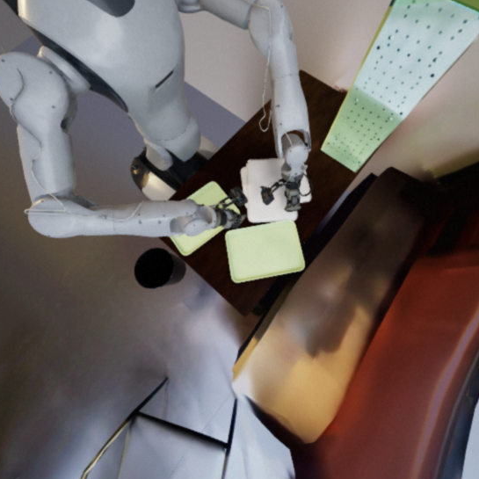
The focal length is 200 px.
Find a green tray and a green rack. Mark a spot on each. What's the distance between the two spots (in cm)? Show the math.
Green tray: at (264, 245), depth ≈ 85.6 cm
Green rack: at (446, 10), depth ≈ 42.0 cm
Gap in the image plane ≈ 64.4 cm
Depth gap = 85.6 - 42.0 = 43.6 cm
Straight-line distance = sqrt(gap in the image plane^2 + depth gap^2) = sqrt(64.4^2 + 43.6^2) = 77.8 cm
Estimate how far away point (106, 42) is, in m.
0.431
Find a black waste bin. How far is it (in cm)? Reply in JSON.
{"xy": [158, 260], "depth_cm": 155.3}
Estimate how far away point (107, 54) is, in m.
0.441
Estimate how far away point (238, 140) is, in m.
1.005
